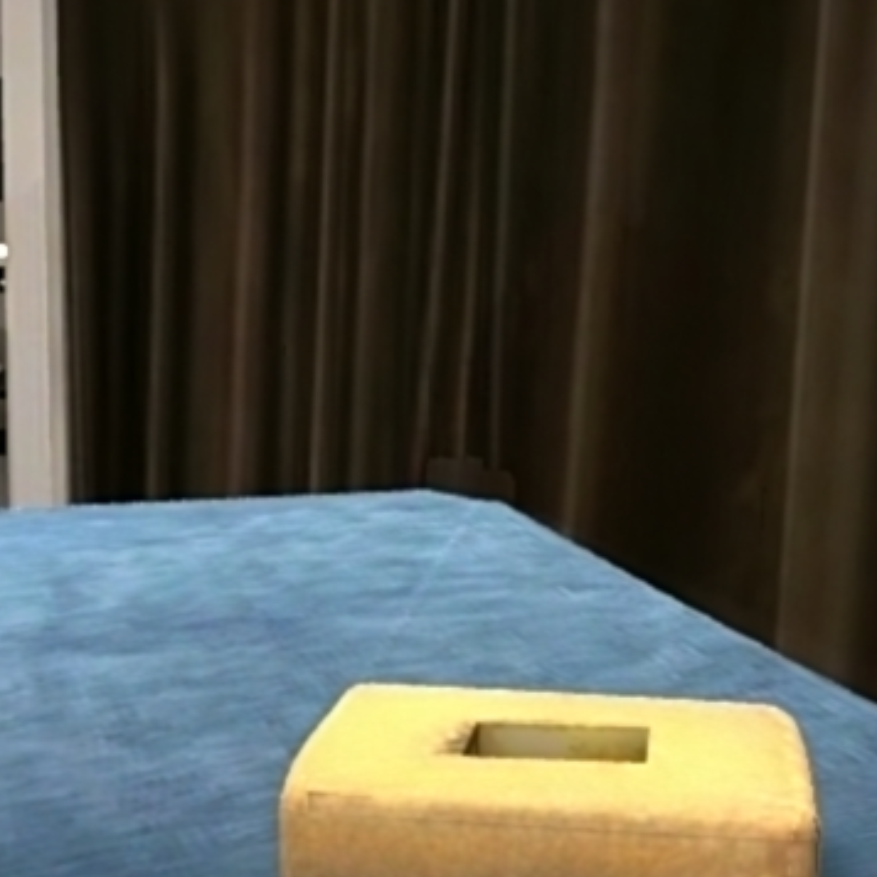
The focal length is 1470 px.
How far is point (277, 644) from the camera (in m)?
0.484
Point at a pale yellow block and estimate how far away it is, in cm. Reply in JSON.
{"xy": [422, 764], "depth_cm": 29.9}
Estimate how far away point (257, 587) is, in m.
0.554
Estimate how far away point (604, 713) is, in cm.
33.4
